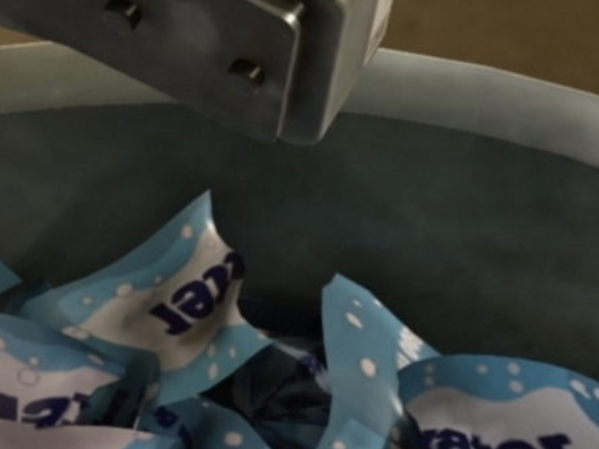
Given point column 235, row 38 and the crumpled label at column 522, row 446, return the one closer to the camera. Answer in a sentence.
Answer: Comparing how far point column 235, row 38 and the crumpled label at column 522, row 446 are from the camera, the nearer is point column 235, row 38.
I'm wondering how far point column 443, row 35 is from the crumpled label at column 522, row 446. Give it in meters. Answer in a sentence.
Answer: The estimated distance from point column 443, row 35 to the crumpled label at column 522, row 446 is 0.23 m.
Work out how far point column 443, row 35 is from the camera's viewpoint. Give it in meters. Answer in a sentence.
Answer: From where the picture was taken, point column 443, row 35 is about 1.03 m away.
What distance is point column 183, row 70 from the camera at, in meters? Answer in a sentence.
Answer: The depth of point column 183, row 70 is 0.60 m.
